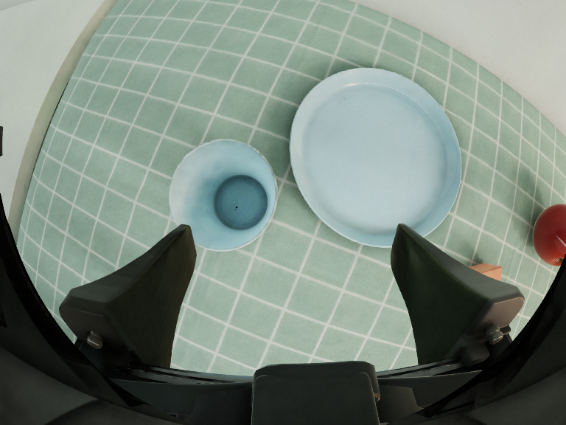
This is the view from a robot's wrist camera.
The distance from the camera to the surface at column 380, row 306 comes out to 24.6 centimeters.
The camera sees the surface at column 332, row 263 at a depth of 24.9 centimeters.
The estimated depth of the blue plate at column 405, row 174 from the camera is 24.6 centimeters.
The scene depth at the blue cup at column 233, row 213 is 24.8 centimeters.
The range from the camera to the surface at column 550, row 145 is 25.0 centimeters.
